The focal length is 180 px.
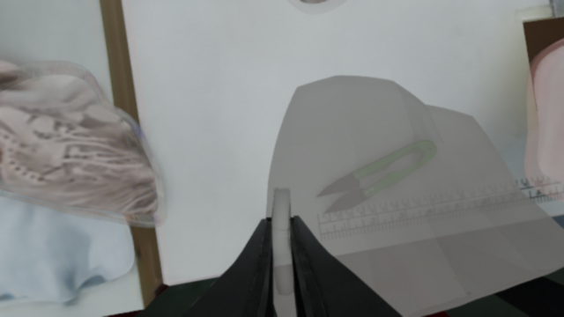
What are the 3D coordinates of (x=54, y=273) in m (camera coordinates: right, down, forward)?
(-0.172, 0.087, 0.134)

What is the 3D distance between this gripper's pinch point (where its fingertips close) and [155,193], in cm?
10.9

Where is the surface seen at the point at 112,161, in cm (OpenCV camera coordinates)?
(-12.7, 0.2, 13.2)

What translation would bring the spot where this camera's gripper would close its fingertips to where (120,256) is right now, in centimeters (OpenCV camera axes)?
(-12.6, 4.1, 4.5)

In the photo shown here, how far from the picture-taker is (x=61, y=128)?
12.5 cm

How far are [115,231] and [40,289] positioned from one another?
6.8cm

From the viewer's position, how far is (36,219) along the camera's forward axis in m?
0.131

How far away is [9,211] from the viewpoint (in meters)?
0.128

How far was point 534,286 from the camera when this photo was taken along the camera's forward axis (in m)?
0.324

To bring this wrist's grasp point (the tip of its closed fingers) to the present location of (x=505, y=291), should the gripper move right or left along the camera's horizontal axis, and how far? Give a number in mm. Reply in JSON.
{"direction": "right", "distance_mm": 454}

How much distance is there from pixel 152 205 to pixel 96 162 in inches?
1.89

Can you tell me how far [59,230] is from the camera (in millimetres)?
133

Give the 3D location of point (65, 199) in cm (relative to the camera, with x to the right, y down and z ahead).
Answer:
(-14.9, 2.8, 12.2)

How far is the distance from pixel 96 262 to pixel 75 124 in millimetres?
107

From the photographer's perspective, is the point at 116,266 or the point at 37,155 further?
the point at 116,266

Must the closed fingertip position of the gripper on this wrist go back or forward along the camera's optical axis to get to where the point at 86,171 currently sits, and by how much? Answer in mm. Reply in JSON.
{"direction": "forward", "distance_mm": 32}

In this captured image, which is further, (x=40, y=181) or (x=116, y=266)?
(x=116, y=266)

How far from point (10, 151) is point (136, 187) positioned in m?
0.074

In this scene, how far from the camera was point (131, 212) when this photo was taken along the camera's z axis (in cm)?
13.7

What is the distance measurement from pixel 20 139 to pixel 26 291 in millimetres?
114

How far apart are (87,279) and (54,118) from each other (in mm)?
124

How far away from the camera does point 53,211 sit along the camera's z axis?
13.4 cm

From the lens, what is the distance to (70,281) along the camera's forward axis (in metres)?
0.136

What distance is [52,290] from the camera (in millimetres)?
135
